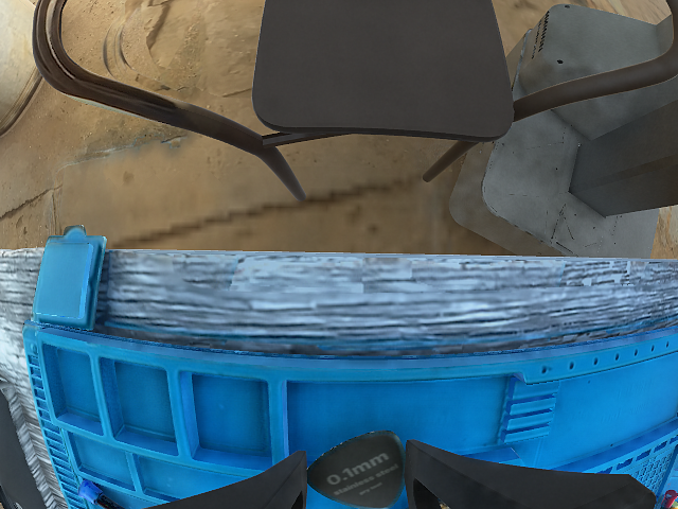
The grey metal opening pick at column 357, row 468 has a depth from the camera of 9.2 cm.
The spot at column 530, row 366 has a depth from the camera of 11.0 cm.
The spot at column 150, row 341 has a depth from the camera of 12.3 cm.
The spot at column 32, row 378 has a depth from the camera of 11.9 cm.
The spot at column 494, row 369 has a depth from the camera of 11.0 cm.
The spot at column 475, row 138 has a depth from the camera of 36.8 cm.
